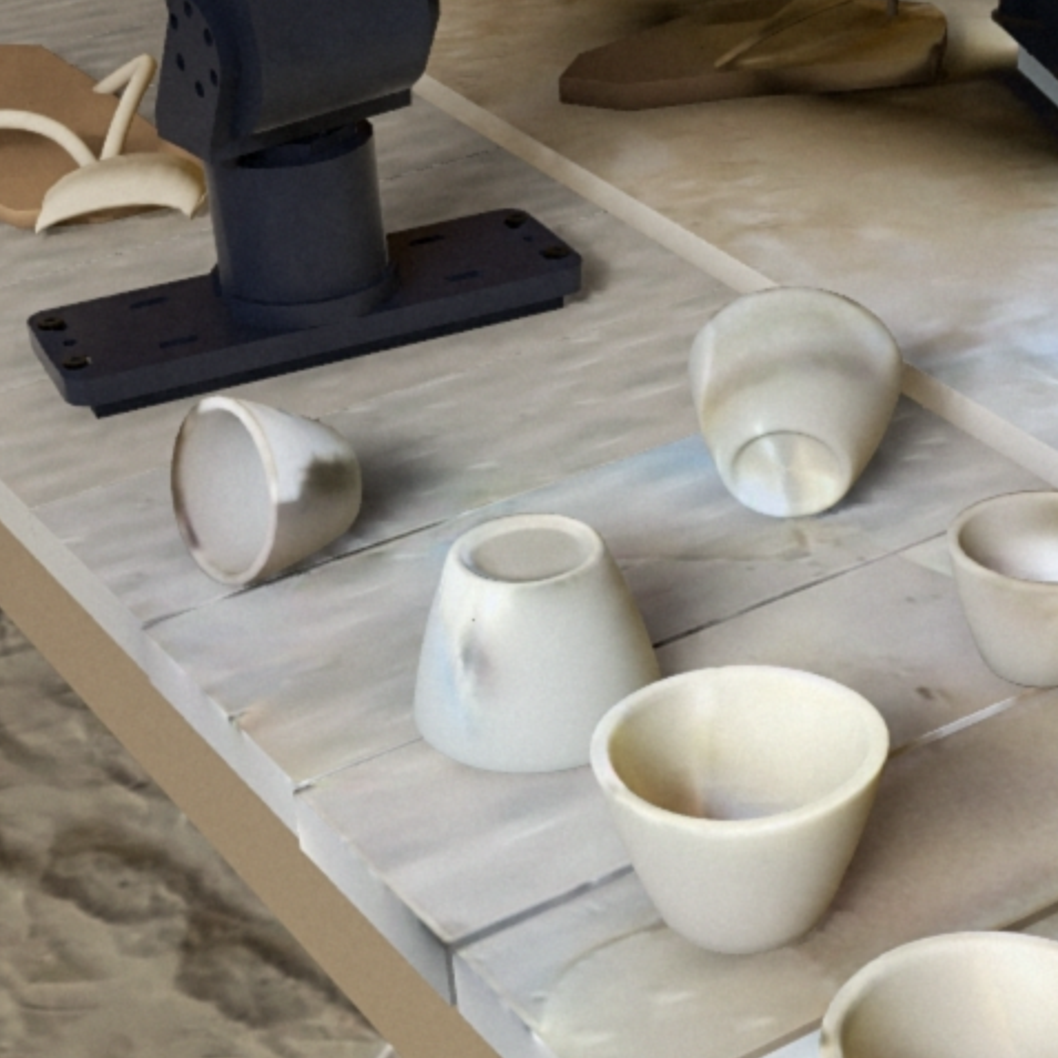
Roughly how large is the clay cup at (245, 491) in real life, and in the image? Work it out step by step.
Physical size ≈ 6.1 cm
Edges: (171, 491), (361, 491)
Apparent size = 361 - 171 = 190 px
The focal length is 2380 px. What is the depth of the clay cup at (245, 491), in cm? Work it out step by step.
Distance = focal length · physical size / apparent size = 2380 · 6.1 / 190 = 76.4 cm
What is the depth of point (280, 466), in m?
0.710
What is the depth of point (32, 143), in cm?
106.1
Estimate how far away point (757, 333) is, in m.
0.731
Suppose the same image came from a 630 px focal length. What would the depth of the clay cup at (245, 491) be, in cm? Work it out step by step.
Distance = focal length · physical size / apparent size = 630 · 6.1 / 190 = 20.2 cm
